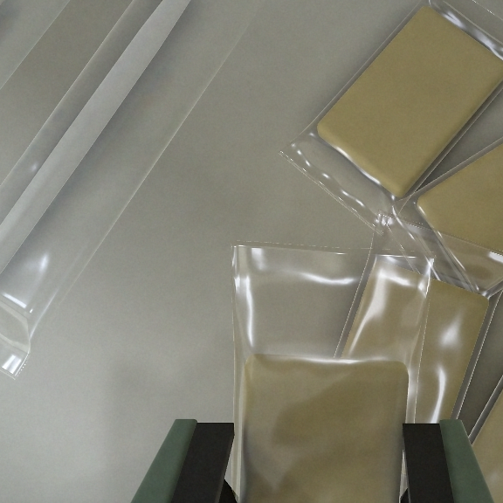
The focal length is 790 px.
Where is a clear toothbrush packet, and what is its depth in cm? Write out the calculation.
Pixel: (15, 302)
Edge pixels: (41, 126), (137, 189)
Apparent size = sqrt((137 - 41)^2 + (189 - 126)^2) = 115 px
Actual size ≈ 3.4 cm
Distance = focal length * actual size / apparent size = 790 * 3.4 / 115 = 23.4 cm
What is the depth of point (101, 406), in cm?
22.9
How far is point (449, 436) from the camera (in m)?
0.15
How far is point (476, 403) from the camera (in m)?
0.23
